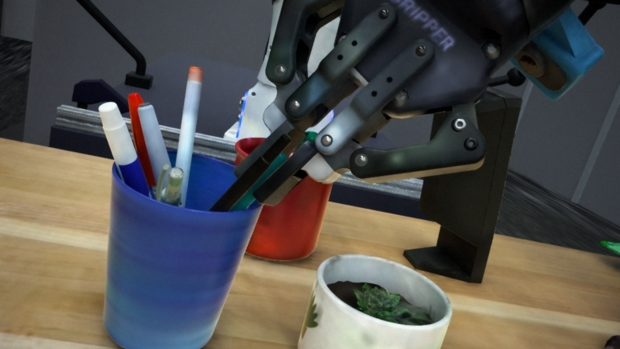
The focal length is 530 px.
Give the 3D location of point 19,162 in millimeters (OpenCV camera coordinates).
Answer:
(-271, -11, 498)

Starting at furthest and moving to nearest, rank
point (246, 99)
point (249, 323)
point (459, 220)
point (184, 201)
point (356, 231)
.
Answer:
point (246, 99)
point (356, 231)
point (459, 220)
point (249, 323)
point (184, 201)

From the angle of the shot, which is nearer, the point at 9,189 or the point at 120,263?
the point at 120,263

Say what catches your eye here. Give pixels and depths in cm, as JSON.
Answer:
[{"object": "translucent writing utensil", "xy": [173, 180], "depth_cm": 23.6}, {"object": "marker", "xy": [123, 142], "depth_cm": 26.2}, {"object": "black pen", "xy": [231, 196], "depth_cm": 25.3}, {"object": "white pen", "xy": [191, 106], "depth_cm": 29.9}]

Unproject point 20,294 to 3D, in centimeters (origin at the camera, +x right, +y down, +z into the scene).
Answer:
(-16.9, 7.0, 31.3)

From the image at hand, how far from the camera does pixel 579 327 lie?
447 mm

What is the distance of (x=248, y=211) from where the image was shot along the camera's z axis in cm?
26.6

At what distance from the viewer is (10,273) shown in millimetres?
330

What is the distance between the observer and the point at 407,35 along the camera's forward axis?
24.3 centimetres

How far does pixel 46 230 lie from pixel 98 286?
8.3cm

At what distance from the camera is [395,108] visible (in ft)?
0.798

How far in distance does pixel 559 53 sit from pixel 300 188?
0.201 metres

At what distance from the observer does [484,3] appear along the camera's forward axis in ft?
0.706

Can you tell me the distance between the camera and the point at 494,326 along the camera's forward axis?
0.413 m

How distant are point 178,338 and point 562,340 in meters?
0.302

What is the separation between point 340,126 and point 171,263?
0.345 feet

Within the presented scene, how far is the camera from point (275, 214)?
0.413m

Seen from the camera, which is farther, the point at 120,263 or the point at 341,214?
the point at 341,214
